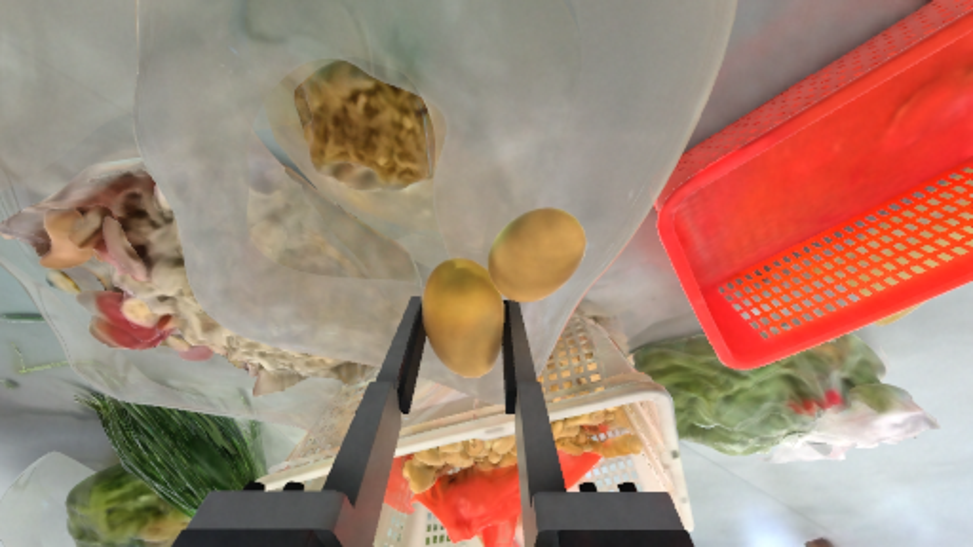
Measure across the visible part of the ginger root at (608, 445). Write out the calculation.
True span ≈ 12.3 cm
Opposite edges: (562, 450), (642, 443)
Apparent span = √((642 - 562)² + (450 - 443)²) = 80 px
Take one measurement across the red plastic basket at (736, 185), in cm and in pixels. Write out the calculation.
True span ≈ 22.8 cm
Opposite edges: (799, 82), (902, 309)
Apparent span = √((902 - 799)² + (309 - 82)²) = 249 px
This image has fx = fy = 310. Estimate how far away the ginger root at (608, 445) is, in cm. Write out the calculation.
Distance = focal length · true span / apparent span = 310 · 12.3 / 80 = 47.7 cm
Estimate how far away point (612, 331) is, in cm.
44.7
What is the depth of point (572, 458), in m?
0.530
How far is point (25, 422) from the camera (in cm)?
55.8
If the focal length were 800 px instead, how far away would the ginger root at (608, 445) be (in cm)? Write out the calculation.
Distance = focal length · true span / apparent span = 800 · 12.3 / 80 = 123.0 cm
